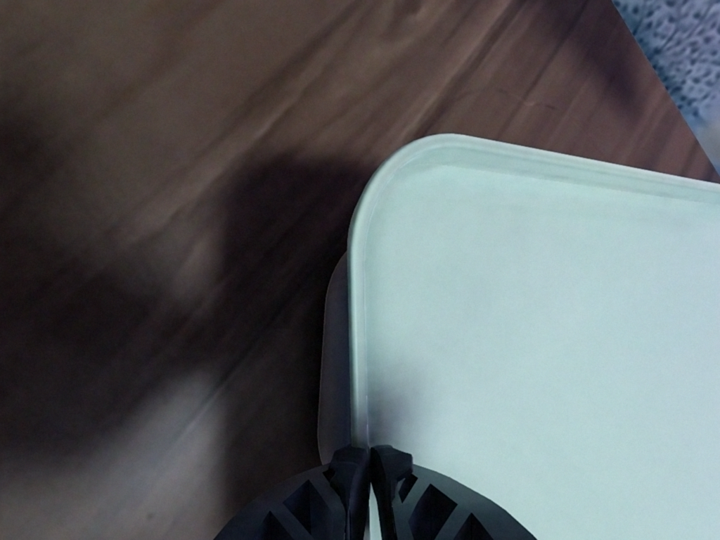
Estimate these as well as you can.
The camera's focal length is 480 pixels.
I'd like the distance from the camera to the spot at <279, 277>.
8.7 inches
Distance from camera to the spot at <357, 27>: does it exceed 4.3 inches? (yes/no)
yes
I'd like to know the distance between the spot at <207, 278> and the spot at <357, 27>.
6.1 inches
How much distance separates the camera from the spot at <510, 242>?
5.9 inches
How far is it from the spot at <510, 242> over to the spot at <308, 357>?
4.6 inches
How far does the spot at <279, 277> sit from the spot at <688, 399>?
7.0 inches
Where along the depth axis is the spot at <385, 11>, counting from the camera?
10.3 inches
